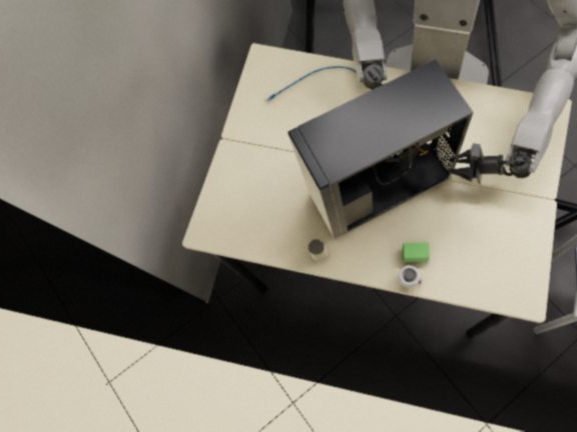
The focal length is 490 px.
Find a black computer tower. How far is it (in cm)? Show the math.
Pixel: (344, 145)
Opposite edges: (307, 187), (467, 103)
Apparent size = √((467 − 307)² + (187 − 103)²) = 181 px
Actual size ≈ 47.3 cm
Distance = focal length × actual size / apparent size = 490 × 47.3 / 181 = 128.0 cm
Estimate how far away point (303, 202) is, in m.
1.62
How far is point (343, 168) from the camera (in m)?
1.20
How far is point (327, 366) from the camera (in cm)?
219.8
